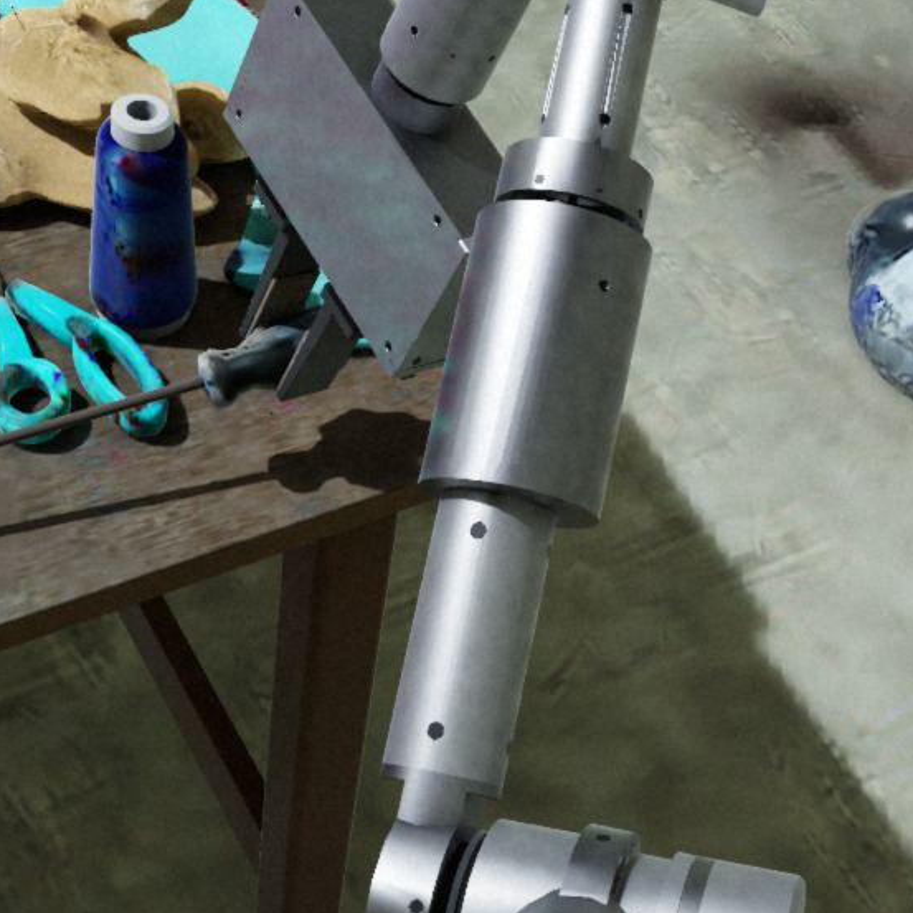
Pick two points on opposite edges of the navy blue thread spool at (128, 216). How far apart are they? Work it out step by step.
True span ≈ 4.6 cm
Opposite edges: (92, 216), (192, 216)
Span in pixels = 192 - 92 = 100 px
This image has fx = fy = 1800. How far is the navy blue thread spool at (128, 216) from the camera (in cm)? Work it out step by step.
Distance = focal length × true span / span in pixels = 1800 × 4.6 / 100 = 82.8 cm
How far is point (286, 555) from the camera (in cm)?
103.3
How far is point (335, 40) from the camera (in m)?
0.71
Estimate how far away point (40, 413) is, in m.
0.82
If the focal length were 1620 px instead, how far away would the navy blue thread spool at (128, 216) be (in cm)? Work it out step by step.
Distance = focal length × true span / span in pixels = 1620 × 4.6 / 100 = 74.5 cm
